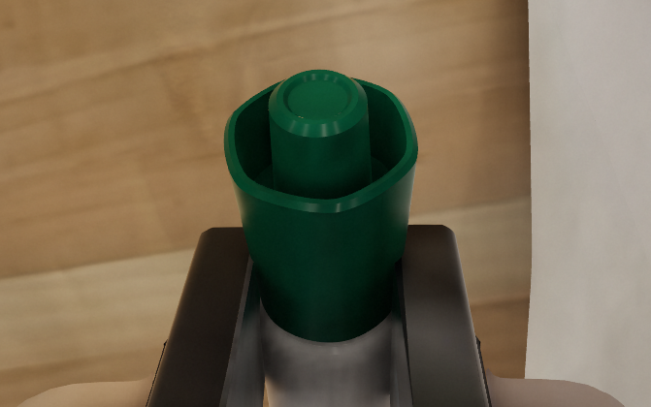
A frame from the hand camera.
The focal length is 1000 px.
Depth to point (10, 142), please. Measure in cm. 24.1 cm
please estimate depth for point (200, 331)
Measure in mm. 90 mm
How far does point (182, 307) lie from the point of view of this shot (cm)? 9.4 cm
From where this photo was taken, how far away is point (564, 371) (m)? 0.198 m
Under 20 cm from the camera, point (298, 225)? yes
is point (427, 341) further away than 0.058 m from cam yes
